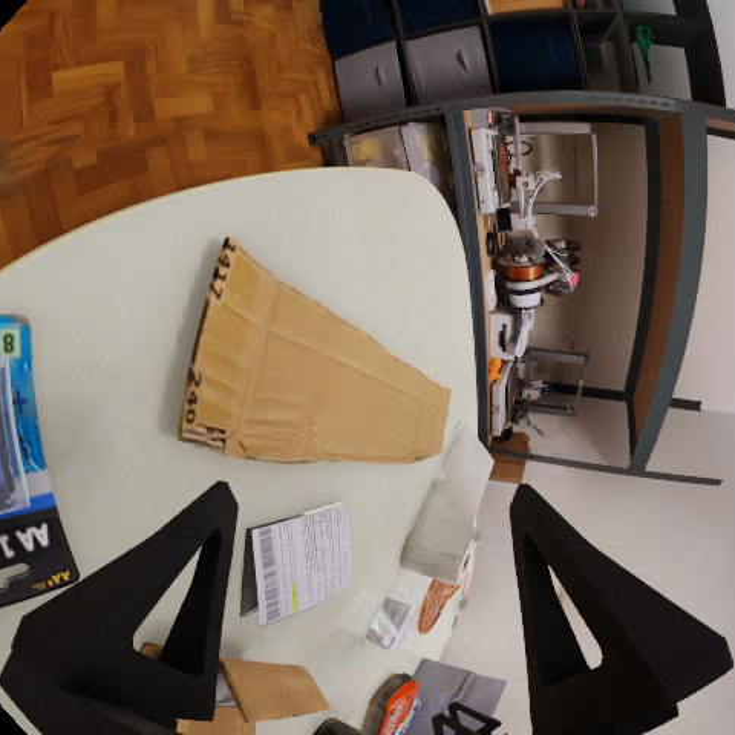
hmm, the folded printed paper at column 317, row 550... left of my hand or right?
Left.
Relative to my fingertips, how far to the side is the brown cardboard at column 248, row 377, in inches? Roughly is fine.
3 in to the left.
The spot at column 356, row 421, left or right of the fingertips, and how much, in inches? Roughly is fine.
1 in to the left.
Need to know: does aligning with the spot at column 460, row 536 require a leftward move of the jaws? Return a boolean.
False
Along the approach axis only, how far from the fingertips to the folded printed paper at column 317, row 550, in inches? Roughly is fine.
3 in.
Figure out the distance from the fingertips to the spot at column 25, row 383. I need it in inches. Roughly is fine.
6 in.
